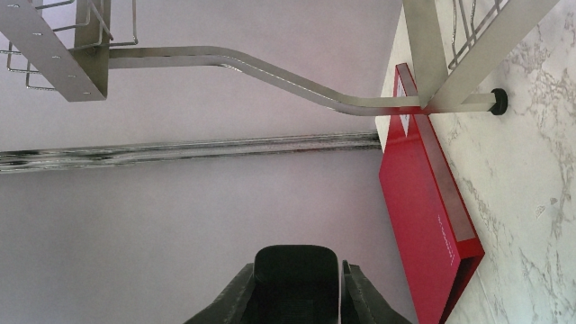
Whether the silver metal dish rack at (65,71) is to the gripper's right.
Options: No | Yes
No
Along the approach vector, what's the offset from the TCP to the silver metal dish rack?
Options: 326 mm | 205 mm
205 mm
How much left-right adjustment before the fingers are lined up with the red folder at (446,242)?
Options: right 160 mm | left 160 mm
right 160 mm
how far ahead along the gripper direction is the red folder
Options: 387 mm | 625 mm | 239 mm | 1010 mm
239 mm
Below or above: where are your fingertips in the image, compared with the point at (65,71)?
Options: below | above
below
